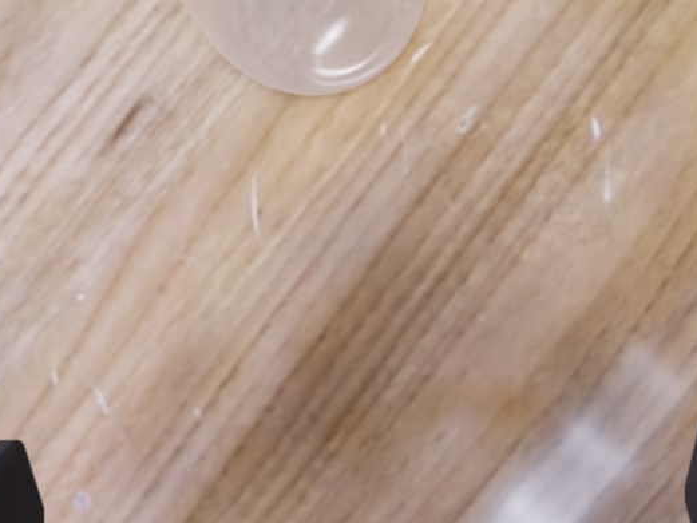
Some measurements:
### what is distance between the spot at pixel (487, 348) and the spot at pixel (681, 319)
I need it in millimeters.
It comes to 51 mm.

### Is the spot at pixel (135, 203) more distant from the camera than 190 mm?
yes

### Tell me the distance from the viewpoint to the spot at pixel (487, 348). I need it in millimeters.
229 mm or so.

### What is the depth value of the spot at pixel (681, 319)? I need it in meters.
The camera is 0.222 m from the spot at pixel (681, 319).

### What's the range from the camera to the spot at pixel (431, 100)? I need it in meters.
Looks like 0.241 m.

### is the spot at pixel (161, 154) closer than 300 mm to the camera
yes

